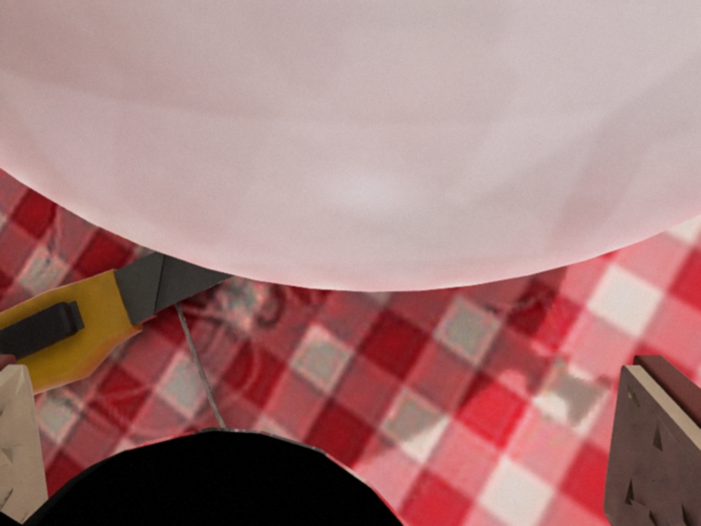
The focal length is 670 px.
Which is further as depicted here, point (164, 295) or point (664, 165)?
point (164, 295)

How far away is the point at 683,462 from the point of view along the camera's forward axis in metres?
0.07

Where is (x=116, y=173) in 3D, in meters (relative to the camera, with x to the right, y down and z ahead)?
(-0.033, -0.013, 0.094)

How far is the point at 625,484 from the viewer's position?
8.3 centimetres

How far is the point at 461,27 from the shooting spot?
70 millimetres

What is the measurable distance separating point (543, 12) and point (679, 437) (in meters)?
0.05

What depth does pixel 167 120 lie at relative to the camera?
0.268 feet

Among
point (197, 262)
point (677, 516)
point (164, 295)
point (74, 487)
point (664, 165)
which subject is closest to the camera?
point (74, 487)

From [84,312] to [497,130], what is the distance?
18.0 cm

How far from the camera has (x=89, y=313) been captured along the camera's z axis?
22.2cm

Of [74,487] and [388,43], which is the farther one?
[388,43]

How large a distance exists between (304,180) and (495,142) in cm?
2.5

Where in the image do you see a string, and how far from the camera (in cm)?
(221, 422), 21.5 cm

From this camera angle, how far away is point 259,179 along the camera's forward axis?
0.09 metres

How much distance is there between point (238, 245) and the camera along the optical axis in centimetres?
10.5

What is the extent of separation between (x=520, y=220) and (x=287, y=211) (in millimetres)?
33

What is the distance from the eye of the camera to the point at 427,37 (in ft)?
0.23

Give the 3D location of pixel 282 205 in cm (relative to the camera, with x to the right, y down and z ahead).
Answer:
(-0.9, -0.8, 9.2)
